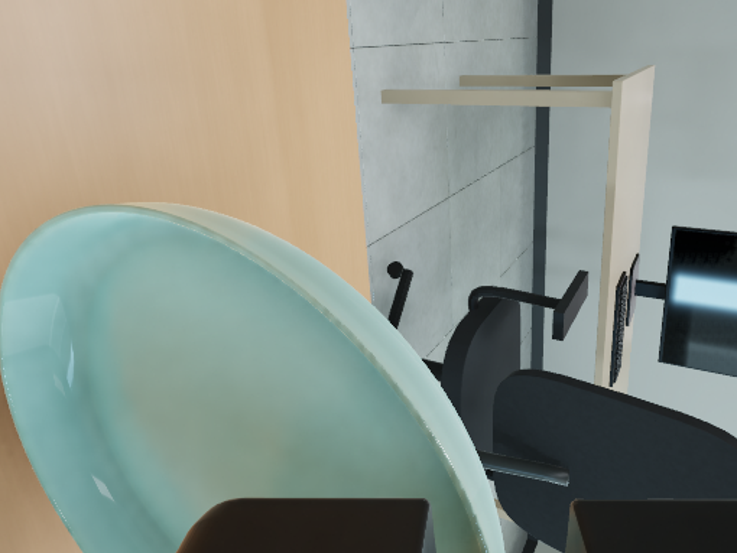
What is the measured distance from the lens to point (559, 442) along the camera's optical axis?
1224mm

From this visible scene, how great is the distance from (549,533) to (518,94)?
111.9cm

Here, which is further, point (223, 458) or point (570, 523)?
point (223, 458)

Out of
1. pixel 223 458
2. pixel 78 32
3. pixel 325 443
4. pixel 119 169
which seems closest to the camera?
pixel 325 443

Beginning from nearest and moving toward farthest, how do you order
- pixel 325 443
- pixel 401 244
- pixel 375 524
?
1. pixel 375 524
2. pixel 325 443
3. pixel 401 244

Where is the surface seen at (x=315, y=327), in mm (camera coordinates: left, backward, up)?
(13, -152, -13)

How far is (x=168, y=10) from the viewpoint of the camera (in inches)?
10.42

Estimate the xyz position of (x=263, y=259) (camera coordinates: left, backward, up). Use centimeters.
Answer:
(2.2, -12.5, 0.4)

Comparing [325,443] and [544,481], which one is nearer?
[325,443]

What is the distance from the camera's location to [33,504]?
25.7 cm

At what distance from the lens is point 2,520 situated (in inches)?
9.76

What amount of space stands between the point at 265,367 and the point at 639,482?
1182 millimetres

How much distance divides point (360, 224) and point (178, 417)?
244mm

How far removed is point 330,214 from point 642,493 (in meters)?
1.054

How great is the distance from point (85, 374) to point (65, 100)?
107 millimetres

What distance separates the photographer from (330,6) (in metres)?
0.357

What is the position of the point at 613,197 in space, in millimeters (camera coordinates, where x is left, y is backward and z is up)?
(-657, -1438, 213)

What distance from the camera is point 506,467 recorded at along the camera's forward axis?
1277mm

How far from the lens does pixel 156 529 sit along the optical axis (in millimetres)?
244

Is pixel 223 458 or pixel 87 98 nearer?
pixel 223 458

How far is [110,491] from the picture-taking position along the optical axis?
0.796ft

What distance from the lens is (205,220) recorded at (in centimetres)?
13.6

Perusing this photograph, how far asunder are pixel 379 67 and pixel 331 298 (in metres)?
1.714
